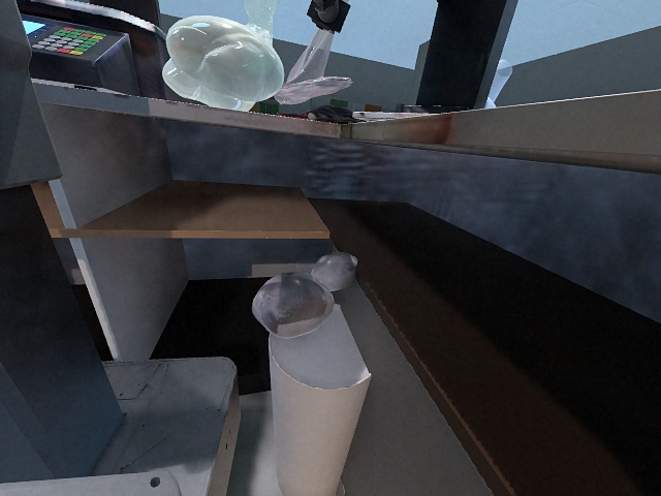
distance from camera to the weighing scale at x=85, y=7: 0.46 metres
range the translucent grey bag at x=306, y=297 to the weighing scale at x=85, y=7: 0.70 metres
point x=152, y=440 distance to camera: 0.43 metres
the translucent grey bag at x=306, y=297 depth value: 0.38 metres
3D distance between point x=436, y=124 and point x=212, y=178: 0.99 metres
which farther point x=574, y=174 or point x=212, y=178: Point x=212, y=178
point x=8, y=409 depth estimate: 0.27 metres
